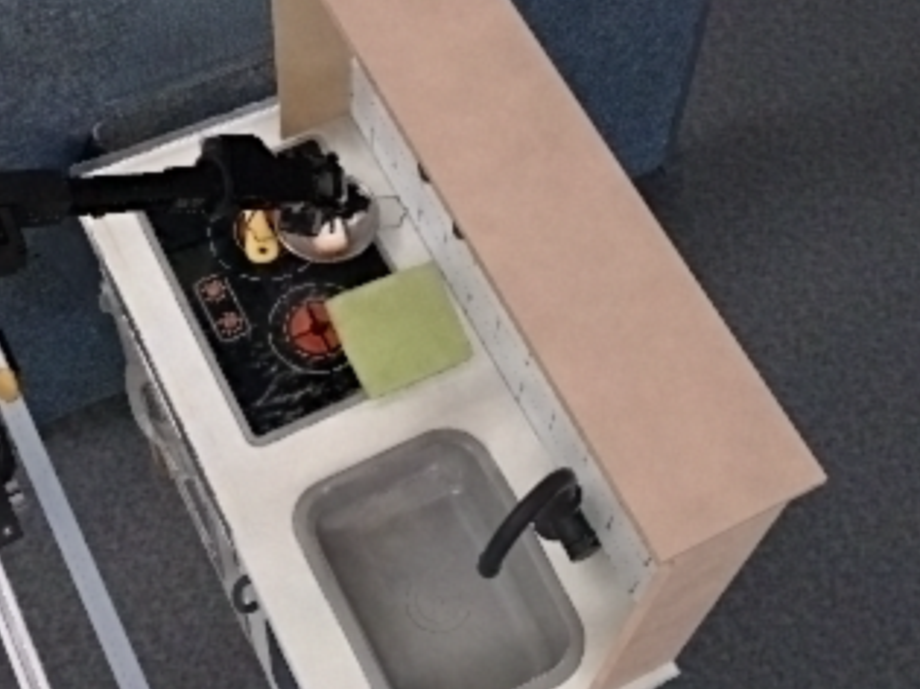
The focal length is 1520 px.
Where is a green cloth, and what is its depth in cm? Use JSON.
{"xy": [372, 331], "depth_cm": 137.4}
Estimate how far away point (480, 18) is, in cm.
102.1
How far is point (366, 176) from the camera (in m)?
1.47
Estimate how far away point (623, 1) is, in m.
1.92
